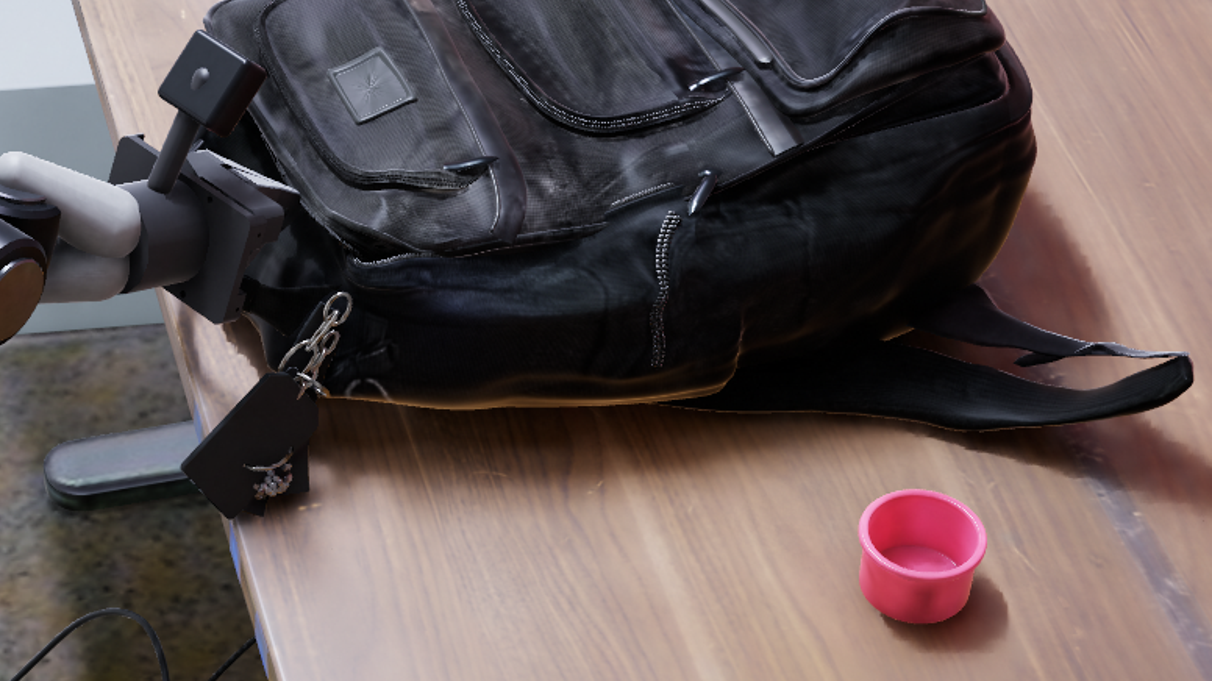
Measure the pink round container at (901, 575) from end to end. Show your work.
Physical span ~ 7.2 cm
Opposite edges: (922, 490), (922, 622)
Span in the image = 622 - 490 = 132 px
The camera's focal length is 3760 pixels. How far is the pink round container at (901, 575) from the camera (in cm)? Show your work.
Depth = focal length * physical span / span in the image = 3760 * 7.2 / 132 = 205.1 cm
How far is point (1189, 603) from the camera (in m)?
2.011
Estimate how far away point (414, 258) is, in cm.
200.9
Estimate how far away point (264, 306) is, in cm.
206.2
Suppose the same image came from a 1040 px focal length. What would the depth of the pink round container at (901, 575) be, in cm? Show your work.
Depth = focal length * physical span / span in the image = 1040 * 7.2 / 132 = 56.7 cm
